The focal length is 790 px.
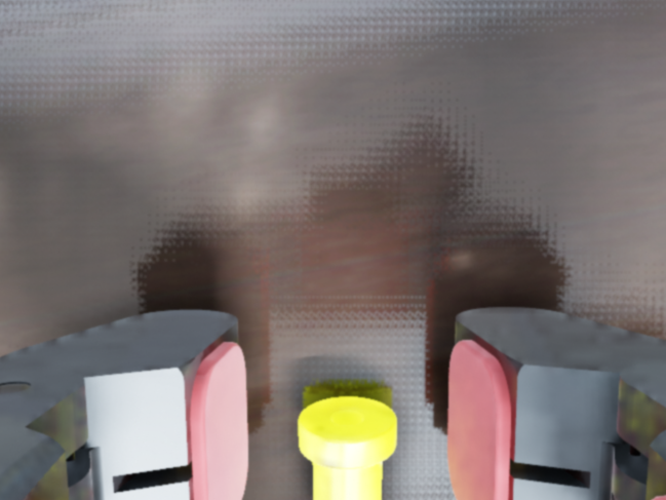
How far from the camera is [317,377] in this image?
189mm

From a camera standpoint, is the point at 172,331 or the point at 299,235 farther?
the point at 299,235

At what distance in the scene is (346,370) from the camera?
0.619 feet

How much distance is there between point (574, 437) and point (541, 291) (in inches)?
2.39

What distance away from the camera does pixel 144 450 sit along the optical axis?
131 mm

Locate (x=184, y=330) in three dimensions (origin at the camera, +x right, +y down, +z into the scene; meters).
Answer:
(-0.030, 0.016, 0.158)

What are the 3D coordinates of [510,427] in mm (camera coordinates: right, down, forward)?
(31, 31, 134)

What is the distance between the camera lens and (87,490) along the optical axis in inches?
4.61

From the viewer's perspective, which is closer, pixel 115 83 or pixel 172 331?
pixel 172 331

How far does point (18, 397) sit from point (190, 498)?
38mm

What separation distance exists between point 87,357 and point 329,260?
0.066 m

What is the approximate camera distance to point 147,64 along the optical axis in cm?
18.1

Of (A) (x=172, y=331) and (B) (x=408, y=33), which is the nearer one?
(A) (x=172, y=331)

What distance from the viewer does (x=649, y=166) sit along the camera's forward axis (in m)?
0.182

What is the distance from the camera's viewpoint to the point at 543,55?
7.05 inches

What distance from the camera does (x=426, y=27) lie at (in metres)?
0.179

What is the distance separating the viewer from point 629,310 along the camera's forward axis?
0.186 metres

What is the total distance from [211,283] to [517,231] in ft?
0.238

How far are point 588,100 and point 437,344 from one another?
2.57 inches

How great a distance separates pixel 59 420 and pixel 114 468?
0.080ft

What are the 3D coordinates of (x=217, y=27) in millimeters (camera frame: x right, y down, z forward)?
(-26, -49, 180)
